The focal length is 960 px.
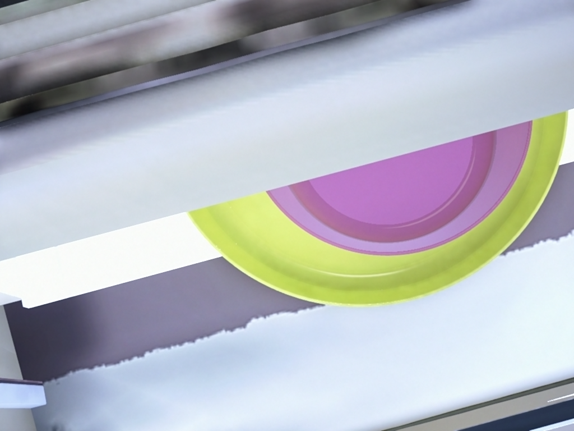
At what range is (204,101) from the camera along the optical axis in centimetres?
17.4

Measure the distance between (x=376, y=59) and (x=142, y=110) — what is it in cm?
4.4

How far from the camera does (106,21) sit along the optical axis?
0.18m

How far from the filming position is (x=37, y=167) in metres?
0.18

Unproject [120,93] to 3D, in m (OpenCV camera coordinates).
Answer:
(-0.029, -0.022, 0.169)

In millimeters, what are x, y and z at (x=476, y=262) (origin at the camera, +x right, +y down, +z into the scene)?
(82, 21, 415)

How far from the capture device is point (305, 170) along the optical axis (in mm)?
225

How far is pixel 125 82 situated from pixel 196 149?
1.09 inches

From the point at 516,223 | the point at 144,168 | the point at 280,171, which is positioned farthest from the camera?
the point at 516,223

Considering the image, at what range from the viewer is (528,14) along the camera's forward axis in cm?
17.1

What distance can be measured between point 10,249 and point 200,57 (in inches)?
3.48

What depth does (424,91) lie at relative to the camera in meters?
0.19

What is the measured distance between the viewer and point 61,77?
0.17 metres

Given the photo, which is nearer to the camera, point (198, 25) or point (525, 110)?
point (198, 25)

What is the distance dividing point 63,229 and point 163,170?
0.04 m

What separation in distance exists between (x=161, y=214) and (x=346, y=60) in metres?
0.08

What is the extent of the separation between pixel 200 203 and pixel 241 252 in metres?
0.20

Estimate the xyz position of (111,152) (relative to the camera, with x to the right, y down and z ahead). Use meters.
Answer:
(-0.033, -0.012, 0.181)

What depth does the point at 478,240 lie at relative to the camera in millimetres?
431

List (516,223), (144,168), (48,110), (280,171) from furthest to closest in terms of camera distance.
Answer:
(516,223)
(280,171)
(144,168)
(48,110)

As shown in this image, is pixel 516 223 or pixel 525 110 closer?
pixel 525 110

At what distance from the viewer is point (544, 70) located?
0.20 m

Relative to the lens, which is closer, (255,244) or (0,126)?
(0,126)
